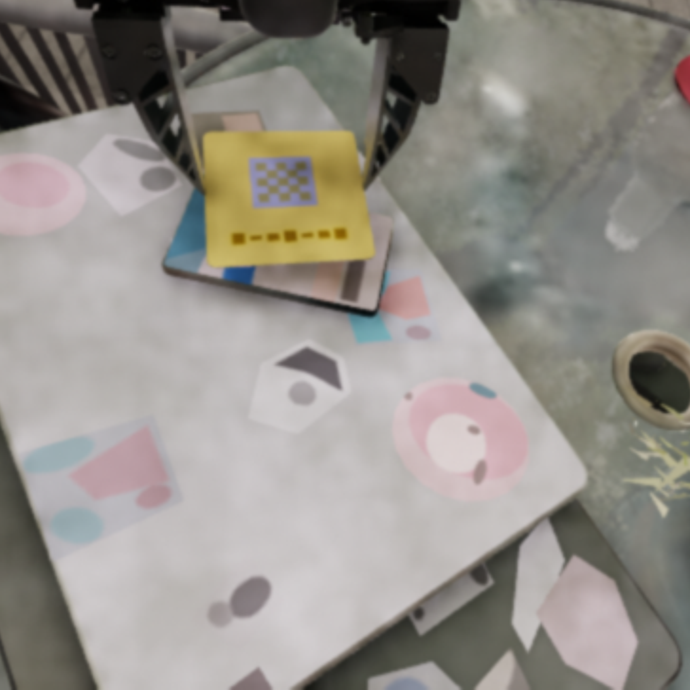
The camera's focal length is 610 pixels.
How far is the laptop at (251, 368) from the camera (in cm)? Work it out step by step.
Physical size ≈ 21.5 cm
Opposite edges: (13, 456), (460, 292)
Size in the image = sqrt((460 - 13)^2 + (456 - 292)^2) = 476 px
Depth = focal length * physical size / size in the image = 610 * 21.5 / 476 = 27.6 cm
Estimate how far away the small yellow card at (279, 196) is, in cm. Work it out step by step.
Physical size ≈ 7.7 cm
Opposite edges: (205, 200), (363, 193)
Size in the image = sqrt((363 - 205)^2 + (200 - 193)^2) = 158 px
Depth = focal length * physical size / size in the image = 610 * 7.7 / 158 = 29.7 cm
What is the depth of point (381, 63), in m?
0.262
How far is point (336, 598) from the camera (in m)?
0.245
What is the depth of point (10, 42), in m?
0.504
